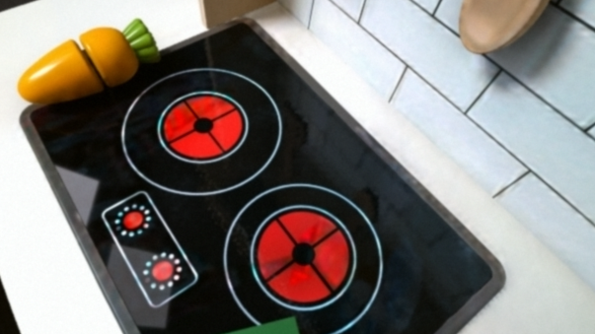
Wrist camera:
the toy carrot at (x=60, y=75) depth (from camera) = 21.7 centimetres
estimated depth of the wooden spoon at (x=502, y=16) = 16.2 centimetres
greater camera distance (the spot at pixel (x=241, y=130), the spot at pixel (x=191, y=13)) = The spot at pixel (x=191, y=13)
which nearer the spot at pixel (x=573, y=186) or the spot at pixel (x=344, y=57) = The spot at pixel (x=573, y=186)
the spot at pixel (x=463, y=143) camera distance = 23.9 centimetres
